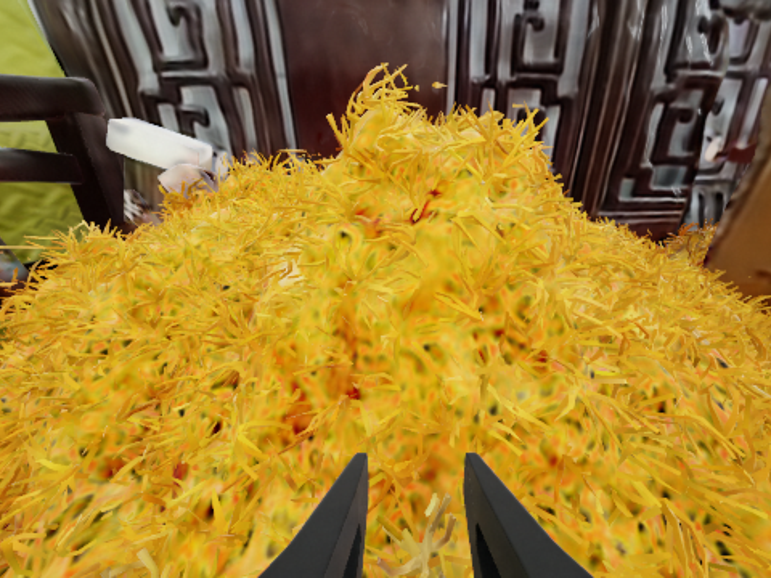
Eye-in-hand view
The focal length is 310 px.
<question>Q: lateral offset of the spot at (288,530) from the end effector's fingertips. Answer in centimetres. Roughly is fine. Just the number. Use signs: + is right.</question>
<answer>-4</answer>
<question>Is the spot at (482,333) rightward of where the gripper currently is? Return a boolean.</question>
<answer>True</answer>
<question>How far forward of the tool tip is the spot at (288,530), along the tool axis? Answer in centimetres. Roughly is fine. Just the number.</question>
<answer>1</answer>
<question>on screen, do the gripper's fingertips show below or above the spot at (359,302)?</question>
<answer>Below</answer>
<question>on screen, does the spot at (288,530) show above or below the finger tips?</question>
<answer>Below</answer>
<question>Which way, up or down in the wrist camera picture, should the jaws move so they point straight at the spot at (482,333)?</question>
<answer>up</answer>
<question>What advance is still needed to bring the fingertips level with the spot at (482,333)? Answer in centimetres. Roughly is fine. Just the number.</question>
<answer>4</answer>
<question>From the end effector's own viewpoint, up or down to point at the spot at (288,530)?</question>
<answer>down</answer>
